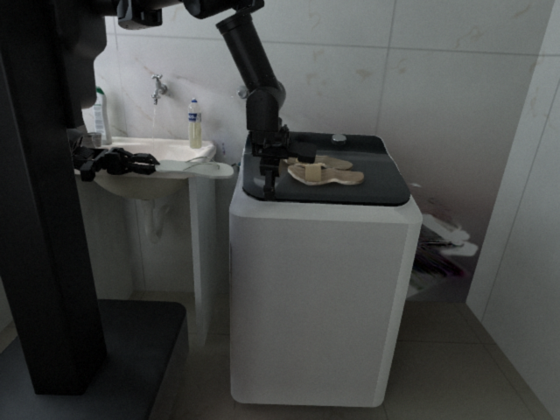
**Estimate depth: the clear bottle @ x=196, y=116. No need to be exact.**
164 centimetres.

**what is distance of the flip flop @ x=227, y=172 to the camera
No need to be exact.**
124 centimetres.

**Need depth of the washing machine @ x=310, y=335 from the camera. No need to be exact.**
128 centimetres.

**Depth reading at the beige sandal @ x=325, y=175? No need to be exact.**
121 centimetres.

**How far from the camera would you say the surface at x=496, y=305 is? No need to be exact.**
184 centimetres.

